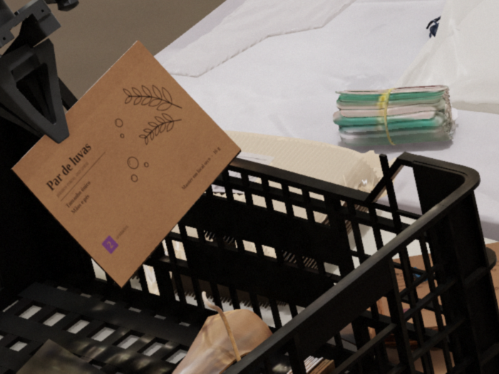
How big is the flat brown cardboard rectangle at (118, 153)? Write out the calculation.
True span ≈ 12.7 cm
Opposite edges: (71, 107), (183, 217)
Span in the image = √((183 − 71)² + (217 − 107)²) = 157 px
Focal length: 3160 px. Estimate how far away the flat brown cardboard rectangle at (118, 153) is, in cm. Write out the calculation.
Distance = focal length × true span / span in the image = 3160 × 12.7 / 157 = 255.6 cm
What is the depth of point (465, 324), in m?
2.468
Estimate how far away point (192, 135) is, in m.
2.564
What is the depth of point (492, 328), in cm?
249.5
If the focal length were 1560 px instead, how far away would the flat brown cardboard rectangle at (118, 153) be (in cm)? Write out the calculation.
Distance = focal length × true span / span in the image = 1560 × 12.7 / 157 = 126.2 cm
